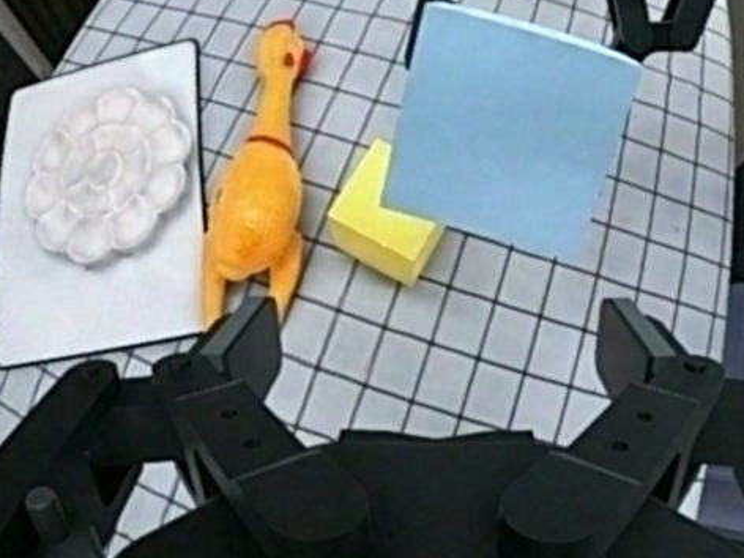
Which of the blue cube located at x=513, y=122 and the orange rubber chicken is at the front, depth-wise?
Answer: the blue cube
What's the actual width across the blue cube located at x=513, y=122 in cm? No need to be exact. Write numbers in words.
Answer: seven centimetres
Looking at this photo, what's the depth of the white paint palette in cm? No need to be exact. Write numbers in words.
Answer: forty-seven centimetres
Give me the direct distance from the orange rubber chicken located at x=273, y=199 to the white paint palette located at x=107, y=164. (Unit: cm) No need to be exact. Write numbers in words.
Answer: nineteen centimetres
